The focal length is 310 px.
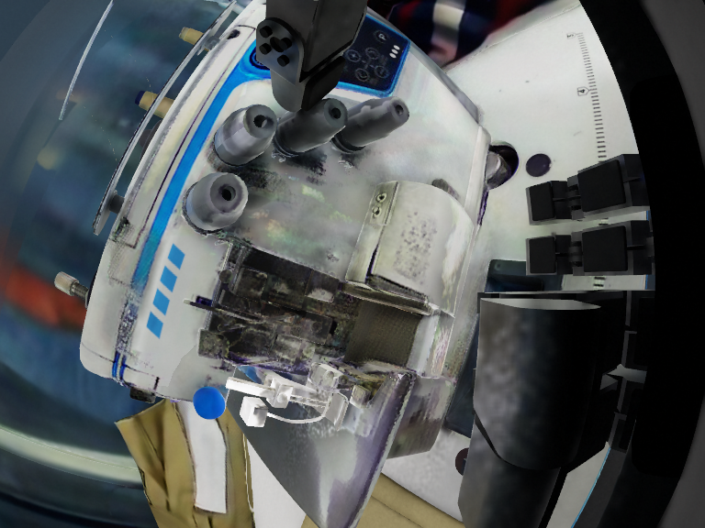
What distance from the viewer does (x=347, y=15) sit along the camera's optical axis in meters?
0.075

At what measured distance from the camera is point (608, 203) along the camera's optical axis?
107 mm

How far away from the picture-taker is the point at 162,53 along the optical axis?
0.407m

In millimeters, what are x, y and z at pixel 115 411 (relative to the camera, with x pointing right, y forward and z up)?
(-435, 401, -270)

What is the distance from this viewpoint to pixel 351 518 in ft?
0.408

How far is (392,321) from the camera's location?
18.4 cm

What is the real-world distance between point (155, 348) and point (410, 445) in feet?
0.546

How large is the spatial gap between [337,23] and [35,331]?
610 millimetres

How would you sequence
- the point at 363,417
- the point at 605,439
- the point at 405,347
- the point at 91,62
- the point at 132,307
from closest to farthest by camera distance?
1. the point at 605,439
2. the point at 132,307
3. the point at 363,417
4. the point at 405,347
5. the point at 91,62

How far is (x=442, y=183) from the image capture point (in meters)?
0.216

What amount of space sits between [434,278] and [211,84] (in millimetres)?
165

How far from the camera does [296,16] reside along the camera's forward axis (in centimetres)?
6.6

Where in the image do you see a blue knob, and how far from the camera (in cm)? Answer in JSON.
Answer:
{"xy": [204, 402], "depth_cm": 12.3}

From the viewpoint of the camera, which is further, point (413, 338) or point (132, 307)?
point (413, 338)

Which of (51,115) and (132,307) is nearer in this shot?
(132,307)

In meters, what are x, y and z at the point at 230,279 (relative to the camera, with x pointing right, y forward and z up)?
(-0.055, 0.131, -0.007)

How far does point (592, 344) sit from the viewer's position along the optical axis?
3.0 centimetres

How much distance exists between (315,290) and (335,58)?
10.9 cm
